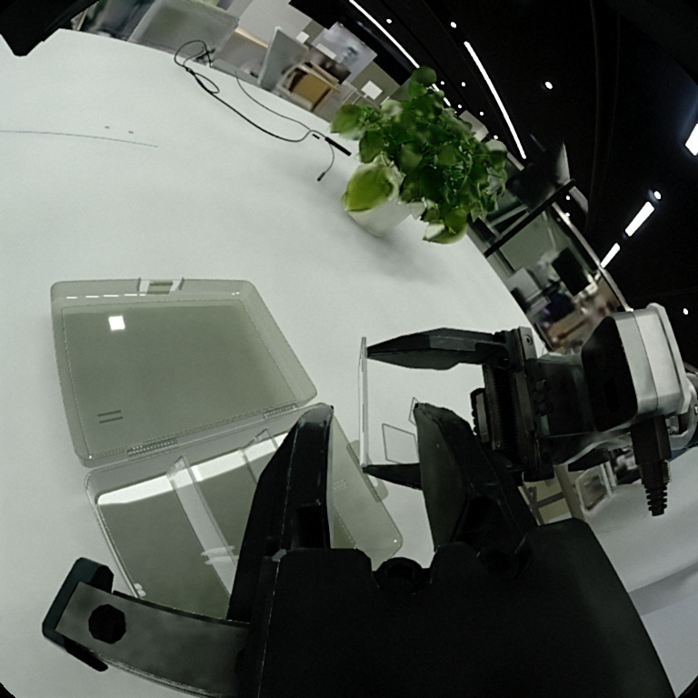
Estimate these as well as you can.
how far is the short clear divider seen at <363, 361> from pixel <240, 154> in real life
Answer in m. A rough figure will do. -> 0.49
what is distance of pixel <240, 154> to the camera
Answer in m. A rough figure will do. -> 0.45
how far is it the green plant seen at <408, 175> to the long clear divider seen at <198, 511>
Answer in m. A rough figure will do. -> 0.54
